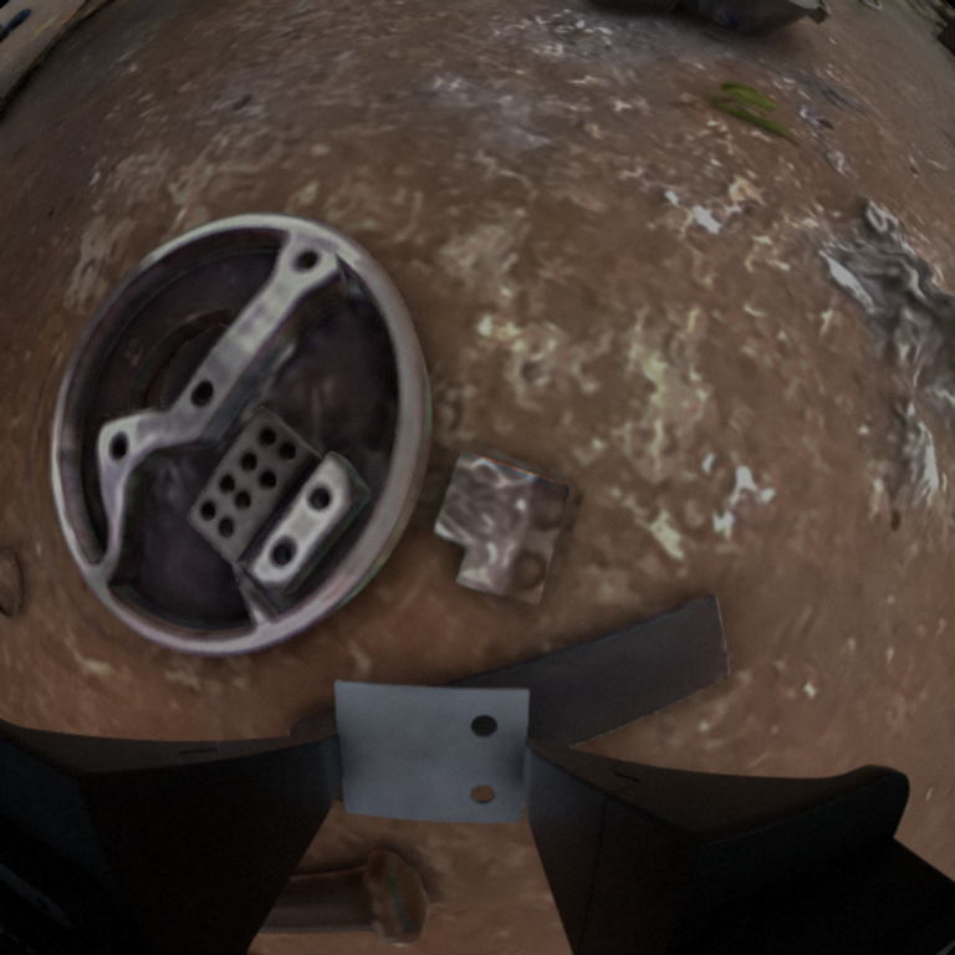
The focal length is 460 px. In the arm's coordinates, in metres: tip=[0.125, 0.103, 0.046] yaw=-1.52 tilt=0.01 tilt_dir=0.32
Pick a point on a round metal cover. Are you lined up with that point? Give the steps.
Round metal cover: pixel (233, 537)
Where the gripper would land: (448, 692)
Gap right in the image ≈ -0.062 m
Gap up in the image ≈ 0.048 m
Image right, in the arm's axes = (cos(yaw), sin(yaw)) = (cos(-1.52), sin(-1.52)) = (0.051, -0.999)
Image up, in the arm's axes = (-sin(yaw), cos(yaw)) = (0.999, 0.051)
Move = gap right × image right + gap up × image up = -0.062 × (0.051, -0.999) + 0.048 × (0.999, 0.051) = (0.045, 0.064) m
Target = tip + move = (0.125, 0.103) + (0.045, 0.064) = (0.170, 0.167) m
Distance to move = √(0.045² + 0.064²) = 0.078 m
Lined up (within 0.02 m)? 0.078 ≥ 0.02, so no
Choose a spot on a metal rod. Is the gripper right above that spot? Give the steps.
Metal rod: pixel (381, 892)
Where the gripper would land: (448, 692)
Gap right in the image ≈ -0.023 m
Gap up in the image ≈ -0.070 m
Image right, in the arm's axes = (cos(yaw), sin(yaw)) = (cos(-1.52), sin(-1.52)) = (0.051, -0.999)
Image up, in the arm's axes = (-sin(yaw), cos(yaw)) = (0.999, 0.051)
Move = gap right × image right + gap up × image up = -0.023 × (0.051, -0.999) + (-0.070) × (0.999, 0.051) = (-0.071, 0.019) m
Target = tip + move = (0.125, 0.103) + (-0.071, 0.019) = (0.054, 0.122) m
Distance to move = √((-0.071)² + 0.019²) = 0.073 m
Lined up (within 0.02 m)? 0.073 ≥ 0.02, so no
